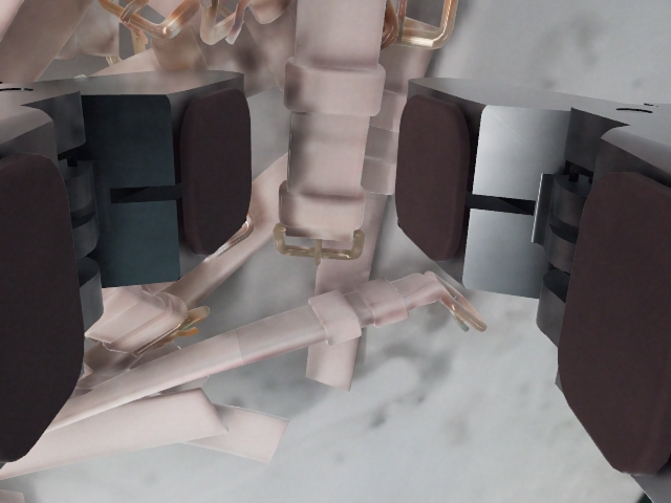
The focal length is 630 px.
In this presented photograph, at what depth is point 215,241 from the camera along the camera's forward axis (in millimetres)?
121

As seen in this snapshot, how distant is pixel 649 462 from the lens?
0.061 metres

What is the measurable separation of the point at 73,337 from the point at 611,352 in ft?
0.202

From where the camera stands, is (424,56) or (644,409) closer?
(644,409)

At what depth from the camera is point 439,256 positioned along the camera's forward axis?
0.117 metres

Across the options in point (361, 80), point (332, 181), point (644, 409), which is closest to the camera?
point (644, 409)

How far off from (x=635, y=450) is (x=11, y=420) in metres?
0.062

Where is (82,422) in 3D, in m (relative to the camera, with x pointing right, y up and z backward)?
(-0.080, -0.054, -0.197)

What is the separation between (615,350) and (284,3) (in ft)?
0.374

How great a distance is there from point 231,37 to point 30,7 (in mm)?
42

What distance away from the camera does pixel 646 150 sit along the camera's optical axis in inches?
2.61

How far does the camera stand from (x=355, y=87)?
0.486 ft

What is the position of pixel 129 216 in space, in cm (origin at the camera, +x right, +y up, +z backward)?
(-3.5, 0.6, -10.6)

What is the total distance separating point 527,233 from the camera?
107mm

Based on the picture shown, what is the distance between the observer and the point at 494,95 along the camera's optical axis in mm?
115

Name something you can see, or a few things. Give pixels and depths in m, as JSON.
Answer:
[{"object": "buckle strap", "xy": [327, 172], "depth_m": 0.166}, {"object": "pink strap", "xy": [253, 346], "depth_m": 0.191}]

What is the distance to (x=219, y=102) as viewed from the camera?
4.55 inches

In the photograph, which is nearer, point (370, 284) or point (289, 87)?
point (289, 87)
